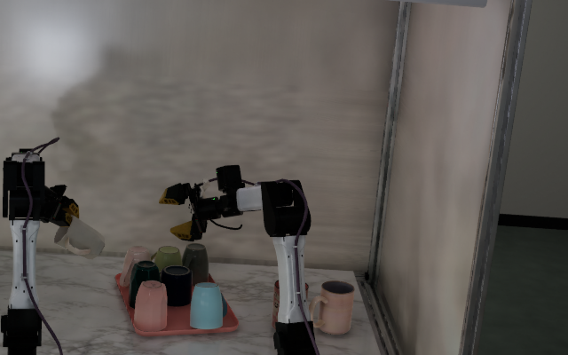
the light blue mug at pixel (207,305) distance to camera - 2.58 m
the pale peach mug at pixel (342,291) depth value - 2.70 m
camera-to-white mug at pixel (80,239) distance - 2.62 m
